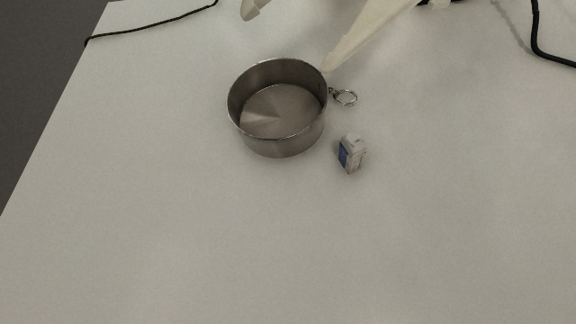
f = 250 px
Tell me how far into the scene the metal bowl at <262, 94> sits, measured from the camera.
That's 23.0 cm.
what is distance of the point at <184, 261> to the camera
Depth: 17.8 cm.
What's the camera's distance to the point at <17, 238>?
Approximately 20.2 cm.
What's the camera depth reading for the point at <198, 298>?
I'd say 16.6 cm.
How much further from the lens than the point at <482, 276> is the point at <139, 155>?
7.0 cm.
